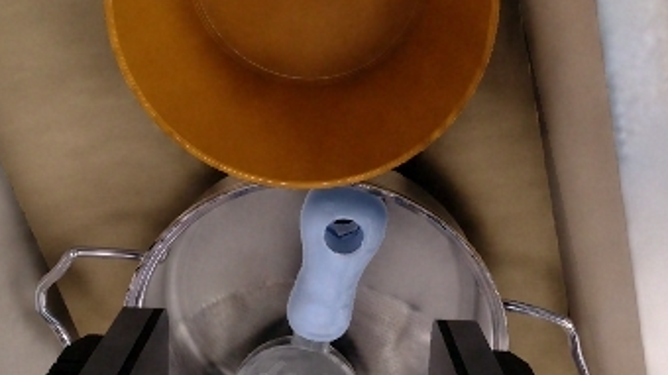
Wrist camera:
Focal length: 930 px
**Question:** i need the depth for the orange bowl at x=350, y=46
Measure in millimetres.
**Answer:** approx. 235 millimeters

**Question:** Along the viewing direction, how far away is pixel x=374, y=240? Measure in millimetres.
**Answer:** approx. 237 millimeters

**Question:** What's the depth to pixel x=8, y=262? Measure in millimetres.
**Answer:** approx. 250 millimeters

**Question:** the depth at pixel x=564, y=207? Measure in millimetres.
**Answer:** approx. 241 millimeters

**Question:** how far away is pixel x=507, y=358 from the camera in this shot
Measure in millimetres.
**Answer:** approx. 146 millimeters

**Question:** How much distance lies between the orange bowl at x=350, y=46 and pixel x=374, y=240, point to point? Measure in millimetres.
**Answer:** approx. 50 millimeters

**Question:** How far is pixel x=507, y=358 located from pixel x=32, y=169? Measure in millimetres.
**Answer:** approx. 158 millimeters

